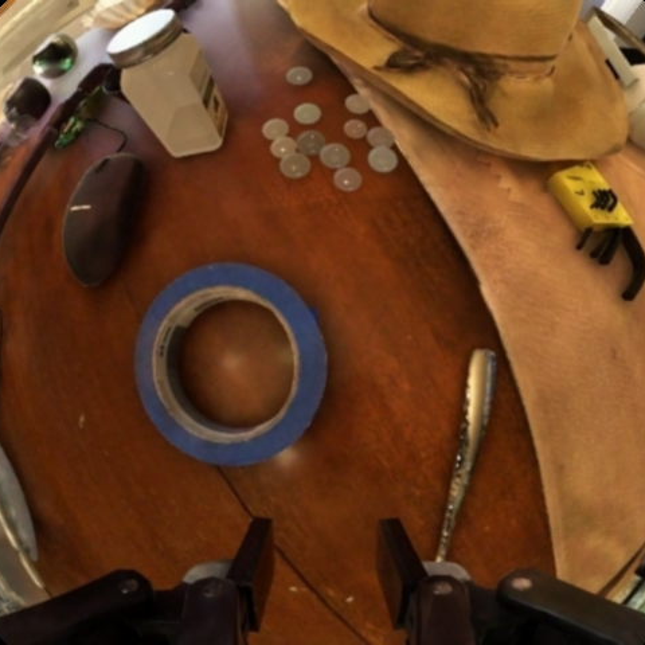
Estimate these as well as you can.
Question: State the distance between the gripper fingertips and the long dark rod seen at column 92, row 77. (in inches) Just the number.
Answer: 16.6

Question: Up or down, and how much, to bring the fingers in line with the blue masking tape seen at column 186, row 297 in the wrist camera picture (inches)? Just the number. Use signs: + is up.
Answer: 3.8

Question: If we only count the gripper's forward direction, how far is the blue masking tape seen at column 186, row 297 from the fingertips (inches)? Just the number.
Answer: 2.0

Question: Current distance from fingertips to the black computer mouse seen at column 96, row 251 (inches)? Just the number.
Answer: 8.3

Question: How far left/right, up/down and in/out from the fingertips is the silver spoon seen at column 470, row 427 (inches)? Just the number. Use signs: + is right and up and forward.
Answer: [3.4, 0.9, 2.7]

